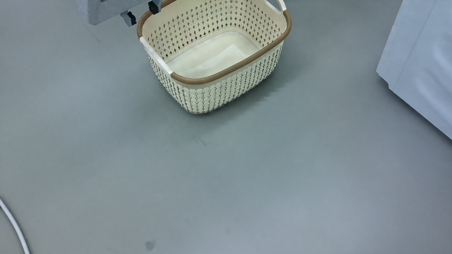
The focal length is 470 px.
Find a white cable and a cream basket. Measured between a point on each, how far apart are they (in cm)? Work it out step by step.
White cable: pixel (10, 217), depth ~ 89.2 cm
Cream basket: pixel (217, 68), depth ~ 108.5 cm
Offset across the image ~ 49.2 cm
Depth offset = 108.5 - 89.2 = 19.3 cm
Total distance = sqrt(offset across the image**2 + depth offset**2) = sqrt(49.2**2 + 19.3**2) = 52.9 cm
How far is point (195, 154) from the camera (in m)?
0.98
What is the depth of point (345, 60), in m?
1.11
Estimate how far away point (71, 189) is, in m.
0.93
